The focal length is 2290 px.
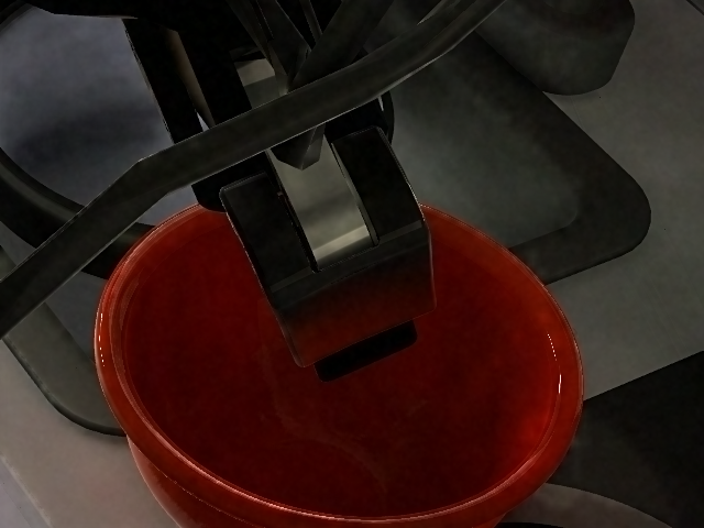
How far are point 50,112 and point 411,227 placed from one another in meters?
0.385

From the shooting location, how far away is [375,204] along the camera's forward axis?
34.7 cm

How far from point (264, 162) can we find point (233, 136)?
0.505ft

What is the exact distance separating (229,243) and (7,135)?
18.6 cm

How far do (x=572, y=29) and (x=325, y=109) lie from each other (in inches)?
16.93

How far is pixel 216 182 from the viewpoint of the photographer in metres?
0.390

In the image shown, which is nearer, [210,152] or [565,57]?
[210,152]

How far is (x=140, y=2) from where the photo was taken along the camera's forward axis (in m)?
0.337

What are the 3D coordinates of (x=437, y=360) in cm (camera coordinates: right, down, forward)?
(2.0, 2.3, 54.8)

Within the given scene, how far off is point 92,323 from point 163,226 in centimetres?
12.6

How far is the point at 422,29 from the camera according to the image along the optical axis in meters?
0.234

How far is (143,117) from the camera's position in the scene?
73.5 cm

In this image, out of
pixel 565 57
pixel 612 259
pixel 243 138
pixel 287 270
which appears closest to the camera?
pixel 243 138

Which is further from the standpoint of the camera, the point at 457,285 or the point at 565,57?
the point at 565,57

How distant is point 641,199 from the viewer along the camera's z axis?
638mm

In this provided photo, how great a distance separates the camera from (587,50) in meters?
0.659

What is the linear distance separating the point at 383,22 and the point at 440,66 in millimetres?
28

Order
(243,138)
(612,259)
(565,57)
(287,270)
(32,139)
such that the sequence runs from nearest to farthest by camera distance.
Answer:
(243,138), (287,270), (612,259), (565,57), (32,139)

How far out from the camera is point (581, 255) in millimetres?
616

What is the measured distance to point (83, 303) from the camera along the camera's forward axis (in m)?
0.638

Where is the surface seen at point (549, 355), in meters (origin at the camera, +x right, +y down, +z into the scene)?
(0.044, 0.021, 0.514)

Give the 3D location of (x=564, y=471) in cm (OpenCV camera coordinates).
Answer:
(5.2, 5.1, 55.9)
